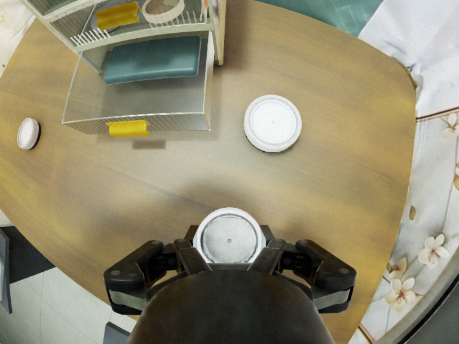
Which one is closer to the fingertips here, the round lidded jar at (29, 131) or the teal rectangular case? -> teal rectangular case
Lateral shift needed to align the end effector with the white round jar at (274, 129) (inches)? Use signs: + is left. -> -2.1
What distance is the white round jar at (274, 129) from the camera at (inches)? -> 9.9
